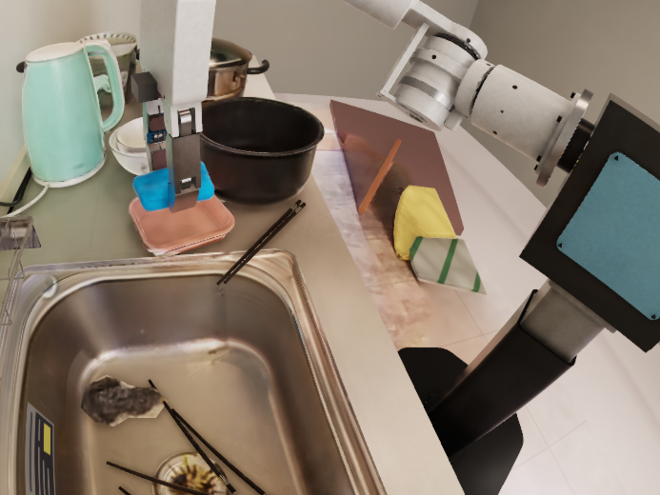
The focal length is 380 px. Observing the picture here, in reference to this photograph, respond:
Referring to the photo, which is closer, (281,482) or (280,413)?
(281,482)

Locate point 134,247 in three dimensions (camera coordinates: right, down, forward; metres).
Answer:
(-0.291, 0.001, 0.513)

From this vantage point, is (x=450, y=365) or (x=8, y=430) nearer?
(x=8, y=430)

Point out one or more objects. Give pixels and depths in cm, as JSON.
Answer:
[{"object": "dark grey crumpled scrap", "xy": [96, 401], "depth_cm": 47.7}, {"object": "wire dish rack", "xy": [16, 237], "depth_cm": 38.0}, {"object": "striped cloth", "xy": [444, 261], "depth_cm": 167.8}, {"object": "teal electric kettle", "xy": [68, 149], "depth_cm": 52.9}, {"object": "yellow cloth", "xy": [422, 210], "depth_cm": 177.9}, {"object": "blue sponge", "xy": [155, 195], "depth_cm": 46.3}]

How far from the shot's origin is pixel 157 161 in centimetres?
49.7

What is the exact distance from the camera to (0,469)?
0.790 feet

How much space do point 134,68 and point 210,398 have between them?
802mm

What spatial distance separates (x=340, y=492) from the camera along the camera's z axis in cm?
37.3

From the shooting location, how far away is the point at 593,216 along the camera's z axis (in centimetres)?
43.6

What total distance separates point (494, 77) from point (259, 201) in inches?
16.63

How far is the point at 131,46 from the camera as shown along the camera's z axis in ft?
2.43

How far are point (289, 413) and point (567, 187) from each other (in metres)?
0.53

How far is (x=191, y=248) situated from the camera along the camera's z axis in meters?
0.53

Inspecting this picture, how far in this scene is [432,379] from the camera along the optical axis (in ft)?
3.61

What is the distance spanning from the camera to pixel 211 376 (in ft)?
1.99

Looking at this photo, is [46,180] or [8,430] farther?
[46,180]

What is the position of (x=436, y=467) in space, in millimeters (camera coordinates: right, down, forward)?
(120, 251, 368)

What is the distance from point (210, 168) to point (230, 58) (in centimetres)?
37.8
